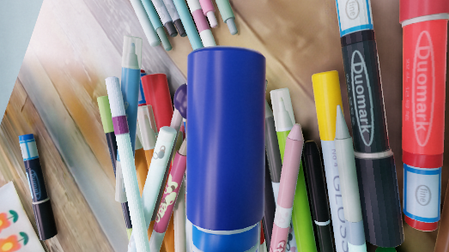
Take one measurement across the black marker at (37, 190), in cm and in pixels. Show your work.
Real span ≈ 14.6 cm
Opposite edges: (25, 134), (49, 239)
Span in pixels = sqrt((49 - 25)^2 + (239 - 134)^2) = 108 px
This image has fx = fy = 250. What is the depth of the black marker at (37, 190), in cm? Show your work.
Distance = focal length * real span / span in pixels = 250 * 14.6 / 108 = 33.8 cm
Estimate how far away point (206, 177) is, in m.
0.055
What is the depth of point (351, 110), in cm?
13.1
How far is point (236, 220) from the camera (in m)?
0.055
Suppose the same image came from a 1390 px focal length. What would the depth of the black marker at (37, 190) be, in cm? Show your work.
Distance = focal length * real span / span in pixels = 1390 * 14.6 / 108 = 187.9 cm
